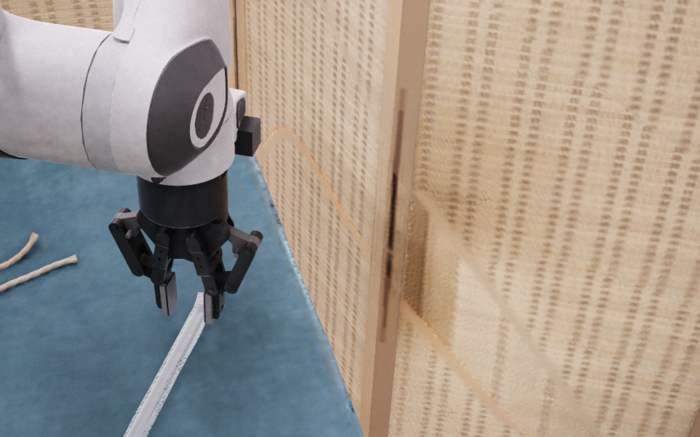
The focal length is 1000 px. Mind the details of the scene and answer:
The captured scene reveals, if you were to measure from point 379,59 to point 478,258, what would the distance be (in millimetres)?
300

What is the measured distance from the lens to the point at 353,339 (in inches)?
59.94

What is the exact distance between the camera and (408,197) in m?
1.276

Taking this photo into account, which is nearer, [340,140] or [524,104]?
[524,104]

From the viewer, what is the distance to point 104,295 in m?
0.977

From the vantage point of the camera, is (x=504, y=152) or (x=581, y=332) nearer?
(x=504, y=152)

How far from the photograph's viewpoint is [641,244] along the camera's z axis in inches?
49.23

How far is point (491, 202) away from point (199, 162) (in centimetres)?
56.6

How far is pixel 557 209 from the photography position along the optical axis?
1.245m

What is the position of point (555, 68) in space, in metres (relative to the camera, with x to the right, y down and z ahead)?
(0.233, -0.170, 1.131)

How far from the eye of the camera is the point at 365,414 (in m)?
1.551

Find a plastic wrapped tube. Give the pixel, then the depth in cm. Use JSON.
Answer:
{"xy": [165, 379], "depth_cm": 88.0}

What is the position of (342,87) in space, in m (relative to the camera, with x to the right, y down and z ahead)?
(-0.010, -0.174, 1.323)

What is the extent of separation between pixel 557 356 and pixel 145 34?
901 millimetres

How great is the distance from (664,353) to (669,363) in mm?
21

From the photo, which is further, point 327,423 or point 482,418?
point 482,418

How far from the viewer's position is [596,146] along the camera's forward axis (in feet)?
3.870

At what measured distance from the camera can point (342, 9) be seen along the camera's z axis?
1.263m
